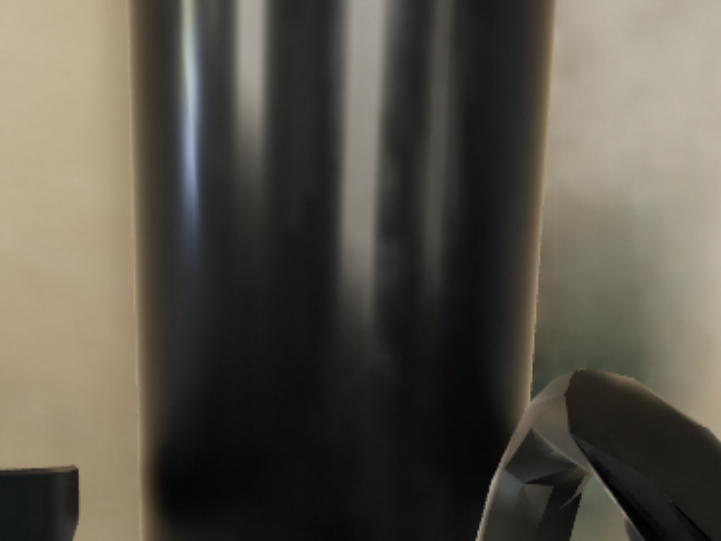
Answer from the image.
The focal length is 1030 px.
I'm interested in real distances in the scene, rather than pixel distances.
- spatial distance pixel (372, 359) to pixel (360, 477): 1.7 centimeters
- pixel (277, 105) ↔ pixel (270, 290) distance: 2.4 centimeters
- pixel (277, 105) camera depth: 13.2 centimeters
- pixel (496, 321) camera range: 14.8 centimeters
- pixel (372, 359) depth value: 13.9 centimeters
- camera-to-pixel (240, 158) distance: 13.5 centimeters
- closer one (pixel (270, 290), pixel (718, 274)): pixel (270, 290)
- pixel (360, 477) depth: 14.3 centimeters
